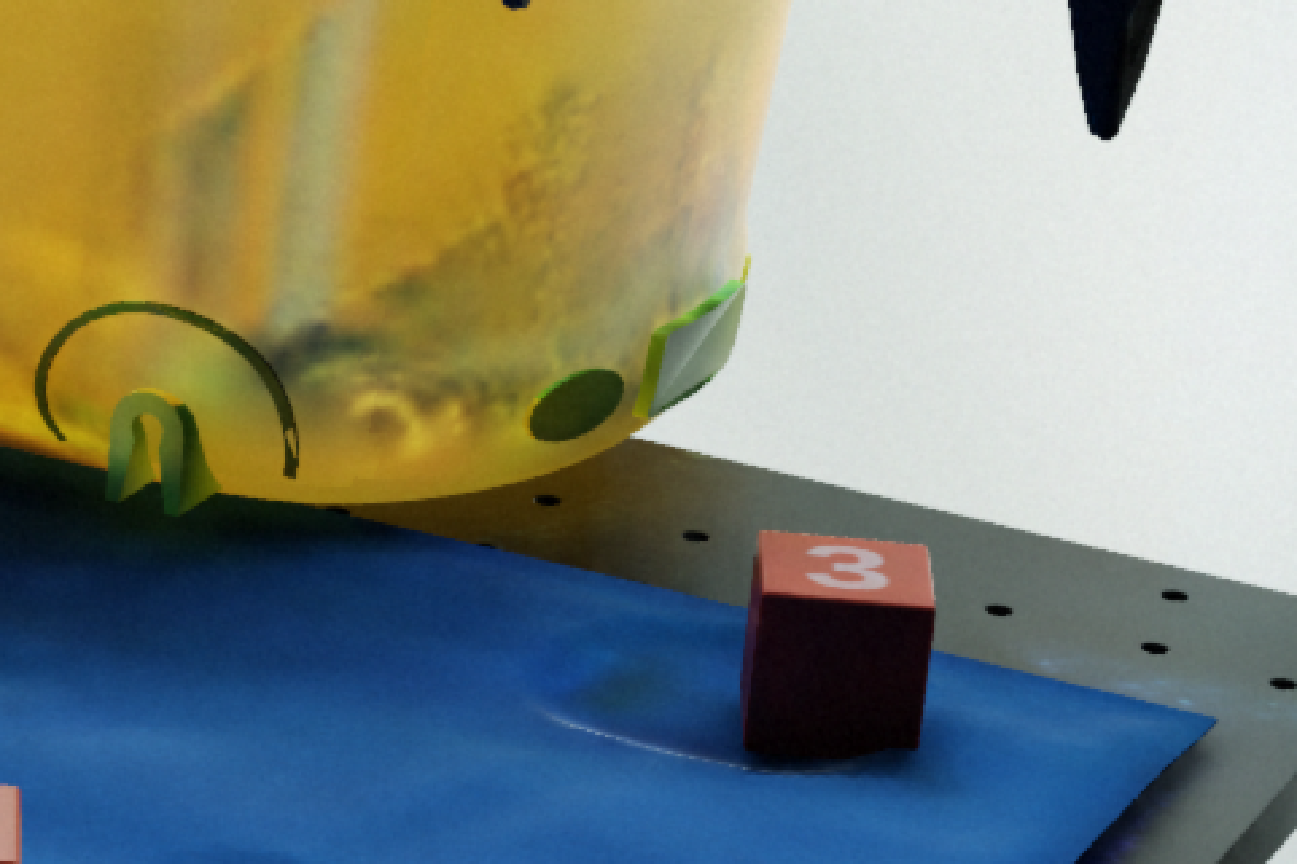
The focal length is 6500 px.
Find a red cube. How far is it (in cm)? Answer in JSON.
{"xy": [867, 606], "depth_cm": 109.9}
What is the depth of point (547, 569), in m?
1.181
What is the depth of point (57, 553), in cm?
117.0
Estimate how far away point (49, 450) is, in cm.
119.6
